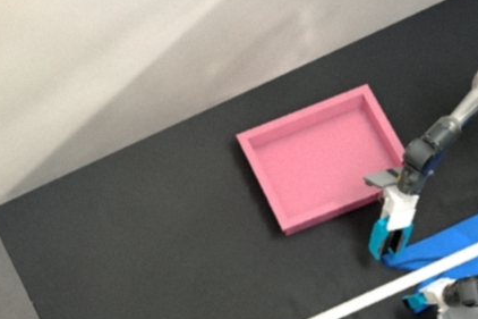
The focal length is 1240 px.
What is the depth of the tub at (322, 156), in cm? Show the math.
Real span ≈ 35.9 cm
Edge pixels: (260, 185), (395, 133)
Span in the image = √((395 − 260)² + (185 − 133)²) = 145 px
Depth = focal length × real span ÷ span in the image = 1240 × 35.9 ÷ 145 = 307.0 cm
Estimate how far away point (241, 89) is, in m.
3.257
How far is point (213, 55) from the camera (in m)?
3.078
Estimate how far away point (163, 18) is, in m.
2.877
